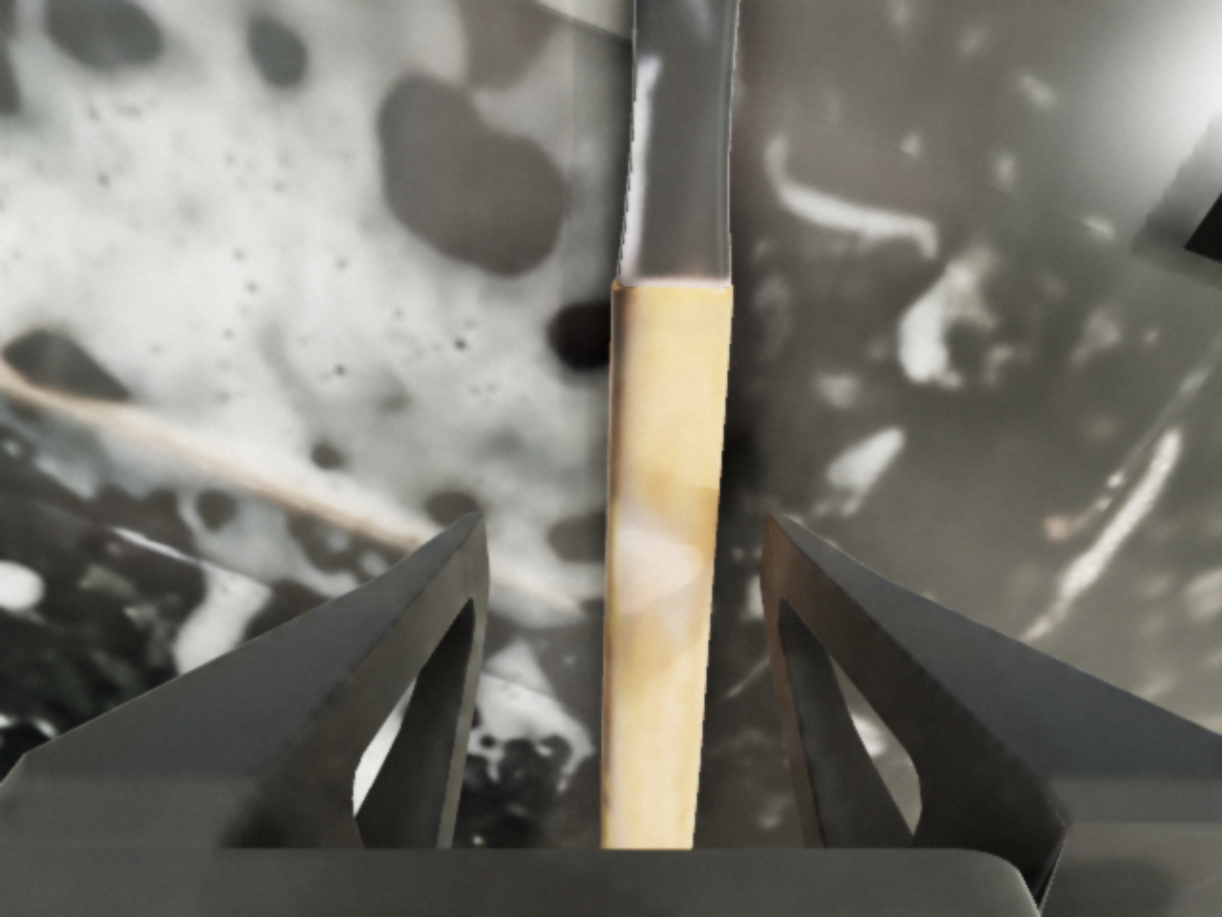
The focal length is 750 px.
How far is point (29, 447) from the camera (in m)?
0.134
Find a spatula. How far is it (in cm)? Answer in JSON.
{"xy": [663, 690], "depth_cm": 14.0}
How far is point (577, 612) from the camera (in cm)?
14.8
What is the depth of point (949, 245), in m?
0.115
